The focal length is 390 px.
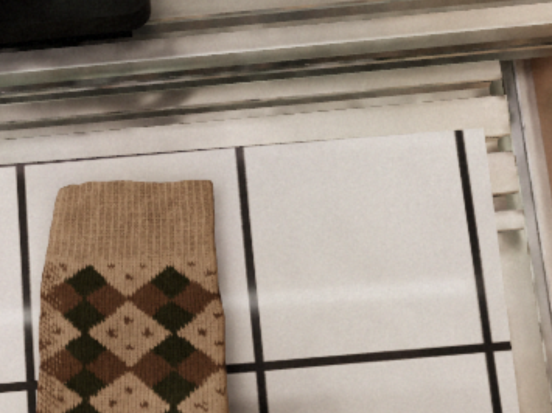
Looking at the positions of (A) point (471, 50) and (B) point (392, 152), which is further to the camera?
(A) point (471, 50)

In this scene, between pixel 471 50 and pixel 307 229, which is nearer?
pixel 307 229

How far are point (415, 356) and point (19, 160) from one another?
0.210 m

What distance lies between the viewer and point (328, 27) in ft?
0.660

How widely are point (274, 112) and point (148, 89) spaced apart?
68mm

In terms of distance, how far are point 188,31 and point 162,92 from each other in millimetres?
30

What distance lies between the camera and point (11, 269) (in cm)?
14.9

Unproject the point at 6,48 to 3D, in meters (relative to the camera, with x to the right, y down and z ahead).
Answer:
(-0.132, -0.077, 0.179)

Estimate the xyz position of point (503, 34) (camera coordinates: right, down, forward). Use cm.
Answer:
(10.2, -7.8, 22.3)

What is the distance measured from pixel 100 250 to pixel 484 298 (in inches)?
6.64

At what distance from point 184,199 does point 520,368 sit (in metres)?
0.212

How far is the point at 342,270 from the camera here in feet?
0.584

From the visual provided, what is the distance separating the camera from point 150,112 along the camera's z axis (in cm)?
20.7

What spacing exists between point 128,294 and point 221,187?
6.3cm

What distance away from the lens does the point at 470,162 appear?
200mm

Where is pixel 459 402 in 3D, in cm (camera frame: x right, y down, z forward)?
(7.7, 8.6, 17.5)

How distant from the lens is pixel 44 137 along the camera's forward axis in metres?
0.186

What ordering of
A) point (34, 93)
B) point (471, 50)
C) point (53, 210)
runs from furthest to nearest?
1. point (471, 50)
2. point (34, 93)
3. point (53, 210)

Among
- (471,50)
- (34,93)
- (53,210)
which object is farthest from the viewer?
(471,50)

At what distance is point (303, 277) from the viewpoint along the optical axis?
174mm

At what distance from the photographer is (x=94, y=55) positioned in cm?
17.7

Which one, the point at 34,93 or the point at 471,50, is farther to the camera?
the point at 471,50

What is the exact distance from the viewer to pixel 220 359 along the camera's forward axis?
14.8 cm
